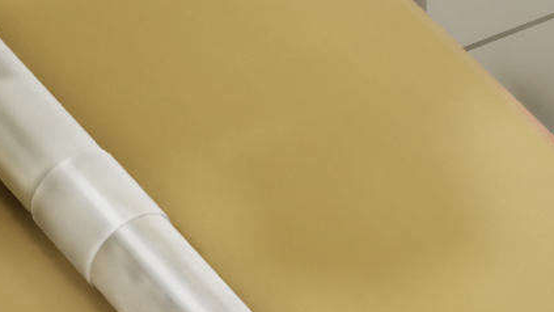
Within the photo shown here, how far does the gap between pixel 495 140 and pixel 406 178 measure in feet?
0.064

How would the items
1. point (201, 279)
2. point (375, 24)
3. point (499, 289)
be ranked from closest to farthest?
point (201, 279) < point (499, 289) < point (375, 24)

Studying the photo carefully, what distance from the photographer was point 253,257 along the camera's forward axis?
0.503 m

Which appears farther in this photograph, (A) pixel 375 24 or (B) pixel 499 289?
(A) pixel 375 24

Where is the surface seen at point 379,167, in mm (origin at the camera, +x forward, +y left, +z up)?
(523, -17, -2)

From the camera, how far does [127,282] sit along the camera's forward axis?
47.8cm

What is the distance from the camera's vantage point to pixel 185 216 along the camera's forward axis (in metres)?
0.507

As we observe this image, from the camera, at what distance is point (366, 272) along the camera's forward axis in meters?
0.504

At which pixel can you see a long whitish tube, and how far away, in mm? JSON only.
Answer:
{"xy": [131, 274], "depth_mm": 478}

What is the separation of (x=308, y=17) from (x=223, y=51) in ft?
0.062

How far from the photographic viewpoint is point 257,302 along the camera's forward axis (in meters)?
0.496

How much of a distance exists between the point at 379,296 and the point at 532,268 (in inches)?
1.08

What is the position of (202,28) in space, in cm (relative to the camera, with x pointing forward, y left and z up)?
(54.1, 1.3, 2.2)

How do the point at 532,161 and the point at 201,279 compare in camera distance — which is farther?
the point at 532,161

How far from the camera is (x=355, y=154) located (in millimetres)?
524

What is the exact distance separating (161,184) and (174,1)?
46 millimetres

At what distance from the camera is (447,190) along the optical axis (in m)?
0.521

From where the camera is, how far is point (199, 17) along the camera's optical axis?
543 mm
